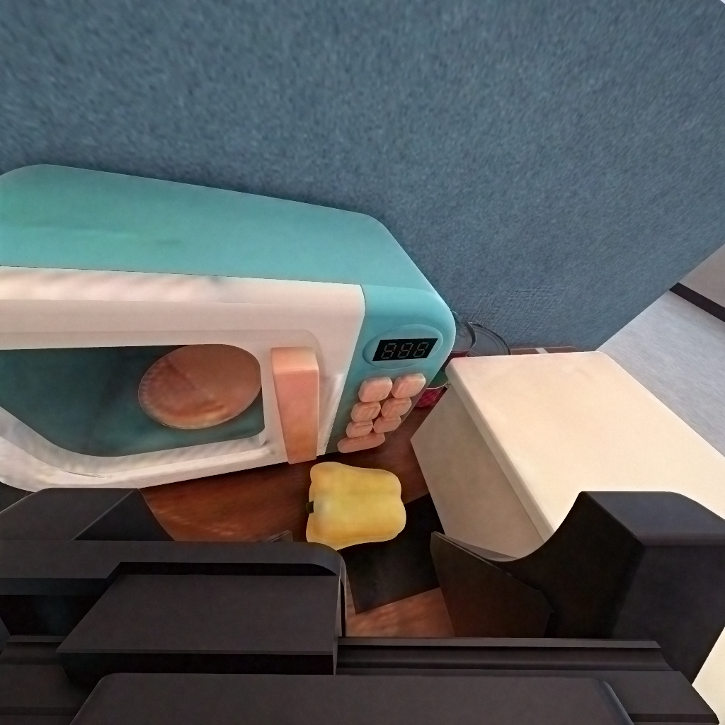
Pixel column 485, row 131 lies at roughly 16.6 centimetres from the camera.
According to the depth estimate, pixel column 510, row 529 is 13.2 centimetres from the camera.
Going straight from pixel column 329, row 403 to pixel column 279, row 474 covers 8.6 centimetres.
